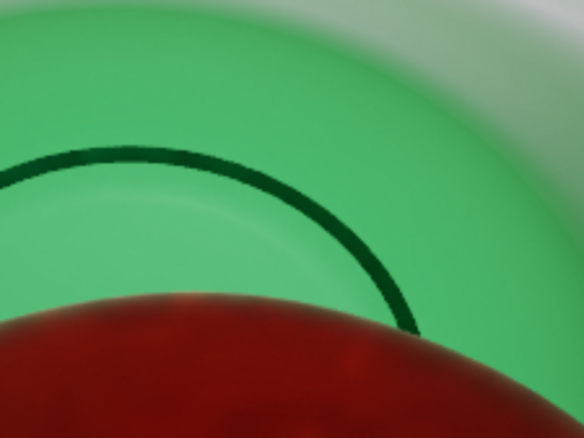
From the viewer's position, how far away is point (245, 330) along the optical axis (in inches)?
4.12

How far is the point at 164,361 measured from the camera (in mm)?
102

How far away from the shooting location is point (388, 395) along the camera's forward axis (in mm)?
99

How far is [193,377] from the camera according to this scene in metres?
0.10

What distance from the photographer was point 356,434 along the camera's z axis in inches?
3.81

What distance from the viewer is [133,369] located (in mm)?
101

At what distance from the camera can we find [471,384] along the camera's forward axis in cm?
10.1

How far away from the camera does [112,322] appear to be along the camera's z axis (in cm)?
10.5

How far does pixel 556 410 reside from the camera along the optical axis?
0.330 feet
